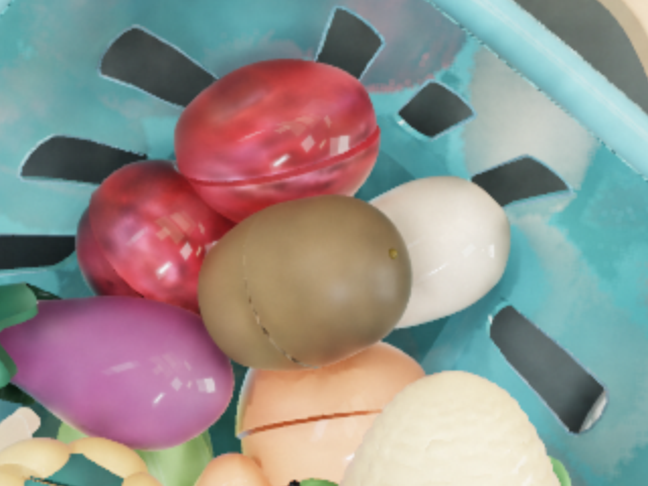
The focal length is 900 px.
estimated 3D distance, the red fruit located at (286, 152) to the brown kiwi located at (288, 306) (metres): 0.043
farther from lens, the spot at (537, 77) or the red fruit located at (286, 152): red fruit located at (286, 152)
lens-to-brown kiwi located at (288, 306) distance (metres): 0.221
